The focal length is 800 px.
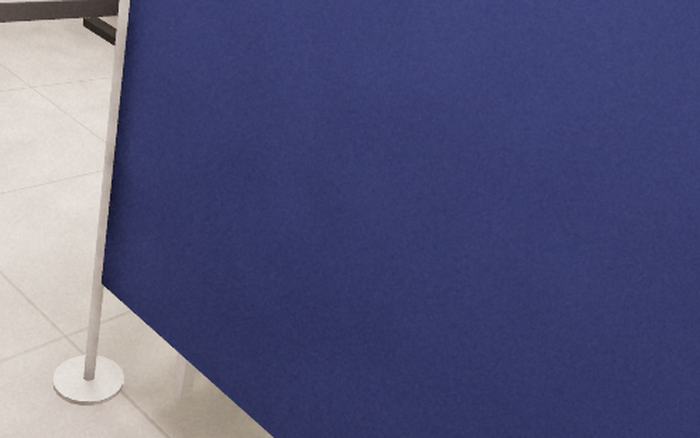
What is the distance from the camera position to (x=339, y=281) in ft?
3.69

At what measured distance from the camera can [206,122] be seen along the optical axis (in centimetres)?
123.0

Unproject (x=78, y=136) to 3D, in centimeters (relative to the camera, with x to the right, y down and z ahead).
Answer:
(-87.1, -26.5, 258.5)

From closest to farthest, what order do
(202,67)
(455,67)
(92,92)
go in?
(455,67) → (202,67) → (92,92)

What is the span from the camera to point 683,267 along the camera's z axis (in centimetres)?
79.6

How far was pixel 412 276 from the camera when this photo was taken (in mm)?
1034

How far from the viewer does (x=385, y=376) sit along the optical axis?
111.0 centimetres

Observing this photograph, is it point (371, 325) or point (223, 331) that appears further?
point (223, 331)

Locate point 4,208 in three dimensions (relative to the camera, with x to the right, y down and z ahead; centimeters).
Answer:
(-91.6, -2.8, 215.1)

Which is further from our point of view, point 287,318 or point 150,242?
point 150,242

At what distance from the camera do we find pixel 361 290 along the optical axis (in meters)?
1.10

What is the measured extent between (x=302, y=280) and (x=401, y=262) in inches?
7.64

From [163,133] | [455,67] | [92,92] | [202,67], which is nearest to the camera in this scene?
[455,67]

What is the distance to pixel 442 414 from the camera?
1058 mm

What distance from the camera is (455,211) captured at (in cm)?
96.4

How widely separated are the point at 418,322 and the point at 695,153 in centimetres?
42.6

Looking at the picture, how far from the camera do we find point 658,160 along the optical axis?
78.6 centimetres

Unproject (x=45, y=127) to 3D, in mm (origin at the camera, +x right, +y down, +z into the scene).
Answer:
(-973, -292, 2584)

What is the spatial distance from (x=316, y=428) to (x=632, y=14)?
77.3 cm

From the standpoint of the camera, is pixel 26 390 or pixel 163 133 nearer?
pixel 163 133

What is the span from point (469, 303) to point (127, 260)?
2.418 ft

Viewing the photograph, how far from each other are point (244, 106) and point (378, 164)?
0.25 meters

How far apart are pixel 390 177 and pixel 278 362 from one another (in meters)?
0.40
